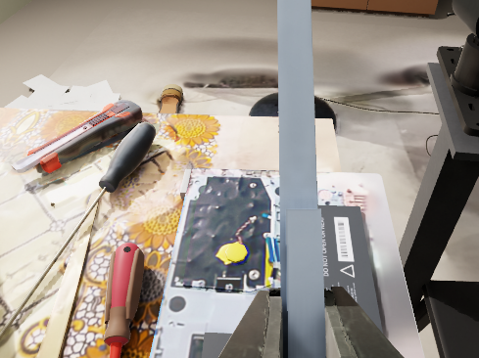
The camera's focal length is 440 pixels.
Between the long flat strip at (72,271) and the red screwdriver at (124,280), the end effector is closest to the red screwdriver.
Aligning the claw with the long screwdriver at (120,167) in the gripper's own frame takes 17.9 cm left and 13.6 cm down.
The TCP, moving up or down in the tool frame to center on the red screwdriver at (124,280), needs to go 17.7 cm down.
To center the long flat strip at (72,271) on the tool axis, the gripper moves 19.5 cm left and 19.0 cm down.
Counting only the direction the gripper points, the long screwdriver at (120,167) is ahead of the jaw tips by 34.8 cm.
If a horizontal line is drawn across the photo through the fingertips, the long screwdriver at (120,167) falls above it.
